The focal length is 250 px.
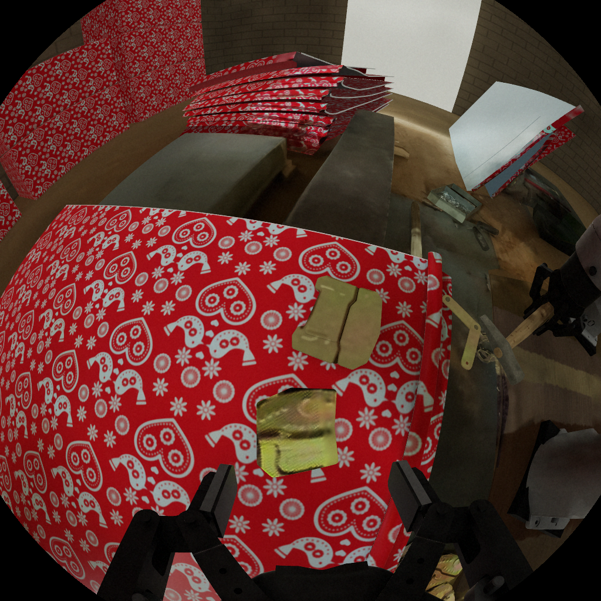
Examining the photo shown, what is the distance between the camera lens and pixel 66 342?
207 millimetres

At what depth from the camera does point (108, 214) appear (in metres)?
0.324

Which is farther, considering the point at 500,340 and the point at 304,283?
the point at 500,340

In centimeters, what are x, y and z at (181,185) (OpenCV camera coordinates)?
(-21.1, -20.3, 36.8)

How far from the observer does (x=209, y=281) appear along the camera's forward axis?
0.246 m

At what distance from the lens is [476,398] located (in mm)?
283

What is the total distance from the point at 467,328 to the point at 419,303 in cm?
20.4

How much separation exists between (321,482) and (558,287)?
40.9cm

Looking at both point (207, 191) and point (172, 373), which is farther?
point (207, 191)

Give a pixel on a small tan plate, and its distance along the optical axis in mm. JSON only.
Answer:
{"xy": [350, 344], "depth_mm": 205}

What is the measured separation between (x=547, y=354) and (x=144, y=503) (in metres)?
0.671

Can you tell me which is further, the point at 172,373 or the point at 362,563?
the point at 172,373

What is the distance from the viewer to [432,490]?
8.1 cm

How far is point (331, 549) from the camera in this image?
0.401 feet

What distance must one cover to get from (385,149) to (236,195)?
1.079ft

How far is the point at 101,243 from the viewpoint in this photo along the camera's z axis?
288 mm

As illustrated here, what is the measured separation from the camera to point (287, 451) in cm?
15.6

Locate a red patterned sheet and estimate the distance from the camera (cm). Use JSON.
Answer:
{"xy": [293, 82], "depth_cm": 50.5}

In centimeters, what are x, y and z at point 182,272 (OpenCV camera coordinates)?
(-13.2, -3.1, 25.2)

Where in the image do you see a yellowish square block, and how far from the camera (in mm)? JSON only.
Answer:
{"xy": [306, 434], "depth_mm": 162}
